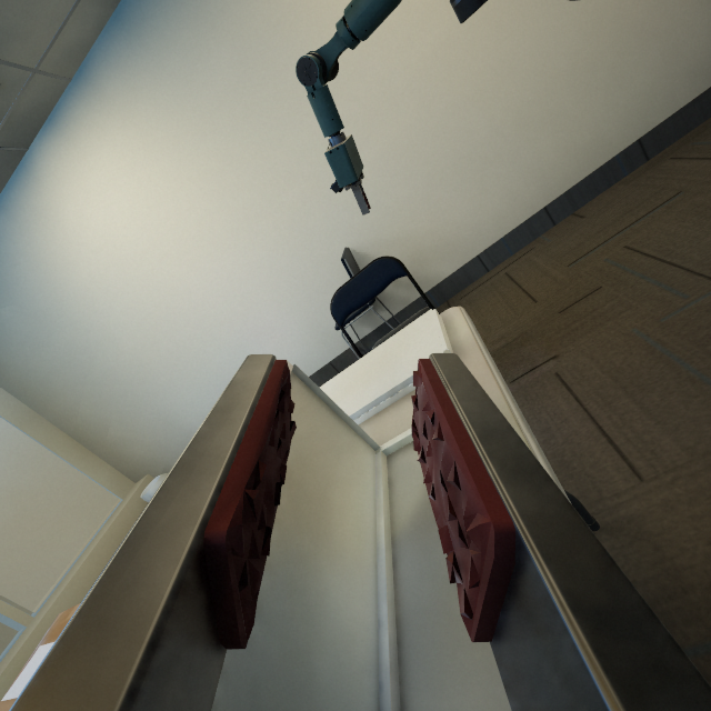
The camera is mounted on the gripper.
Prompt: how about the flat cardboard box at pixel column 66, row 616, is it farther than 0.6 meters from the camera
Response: Yes.

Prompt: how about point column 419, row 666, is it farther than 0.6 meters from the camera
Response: No.

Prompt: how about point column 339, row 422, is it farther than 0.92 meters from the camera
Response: No.

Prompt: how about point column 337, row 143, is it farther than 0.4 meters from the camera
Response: Yes.

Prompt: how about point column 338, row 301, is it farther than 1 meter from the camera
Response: Yes.

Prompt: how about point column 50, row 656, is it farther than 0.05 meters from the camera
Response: No.

